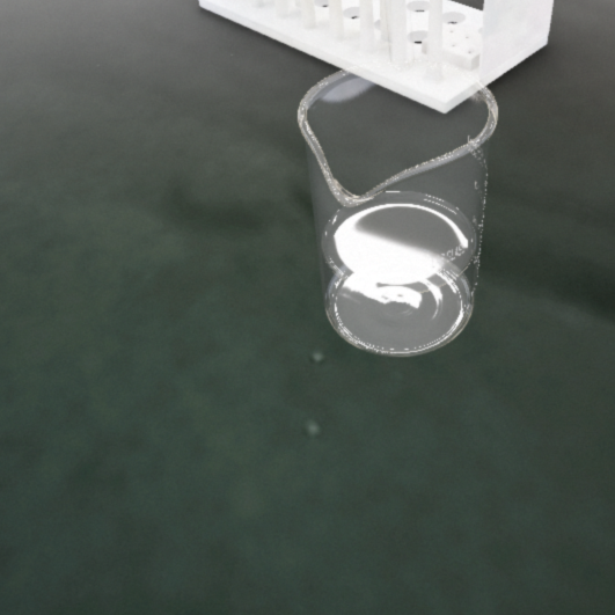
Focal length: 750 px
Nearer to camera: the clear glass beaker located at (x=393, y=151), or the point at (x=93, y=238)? clear glass beaker located at (x=393, y=151)
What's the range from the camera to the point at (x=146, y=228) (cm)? 37.8
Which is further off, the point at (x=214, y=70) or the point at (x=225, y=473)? point at (x=214, y=70)
